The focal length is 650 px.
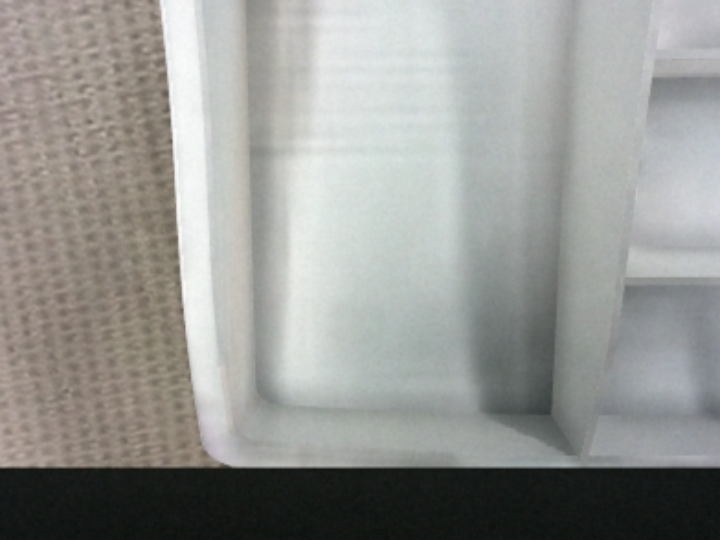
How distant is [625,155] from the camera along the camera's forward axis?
13.3 centimetres

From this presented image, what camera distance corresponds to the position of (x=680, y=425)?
178 millimetres

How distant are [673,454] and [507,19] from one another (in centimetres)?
11.5

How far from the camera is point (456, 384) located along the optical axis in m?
0.18

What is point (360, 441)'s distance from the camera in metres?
0.16

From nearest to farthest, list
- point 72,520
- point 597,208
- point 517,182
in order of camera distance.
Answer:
1. point 72,520
2. point 597,208
3. point 517,182

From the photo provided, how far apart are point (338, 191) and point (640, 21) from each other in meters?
0.08

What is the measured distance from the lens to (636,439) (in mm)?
170

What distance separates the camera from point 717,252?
165mm

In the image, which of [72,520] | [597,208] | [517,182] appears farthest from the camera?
[517,182]

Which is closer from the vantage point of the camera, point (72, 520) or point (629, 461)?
point (72, 520)

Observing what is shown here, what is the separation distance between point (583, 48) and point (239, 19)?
8.2cm

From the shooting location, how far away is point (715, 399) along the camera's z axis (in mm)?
183

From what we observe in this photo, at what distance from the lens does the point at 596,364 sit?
0.15 metres

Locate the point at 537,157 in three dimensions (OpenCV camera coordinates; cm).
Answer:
(4.6, -2.9, 16.8)

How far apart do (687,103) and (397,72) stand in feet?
0.24

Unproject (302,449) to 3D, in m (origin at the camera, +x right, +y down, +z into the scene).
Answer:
(-0.014, 0.043, 0.159)

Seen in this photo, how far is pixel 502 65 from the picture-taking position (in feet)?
0.53

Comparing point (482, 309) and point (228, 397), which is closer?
point (228, 397)

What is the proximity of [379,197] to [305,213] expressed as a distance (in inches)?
0.77

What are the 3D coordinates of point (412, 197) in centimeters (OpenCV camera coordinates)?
(1.4, -1.9, 16.9)

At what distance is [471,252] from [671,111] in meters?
0.06
